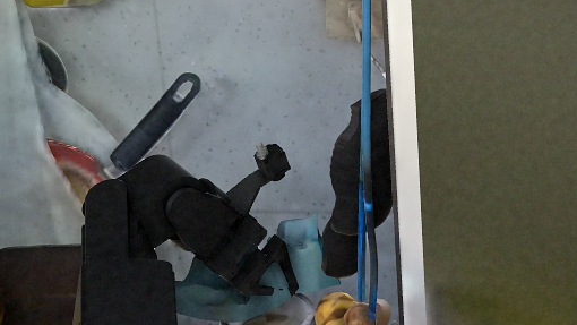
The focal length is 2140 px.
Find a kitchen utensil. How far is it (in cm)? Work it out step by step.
Pixel: (143, 140)
Edges: (134, 127), (155, 146)
Size in pixels = √((155 - 134)² + (146 - 127)²) = 28 px
True size ≈ 3.2 cm
Depth = focal length · true size / size in pixels = 2140 · 3.2 / 28 = 244.6 cm
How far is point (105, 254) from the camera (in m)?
2.000
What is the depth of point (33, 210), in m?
2.561
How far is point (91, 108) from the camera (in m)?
2.635
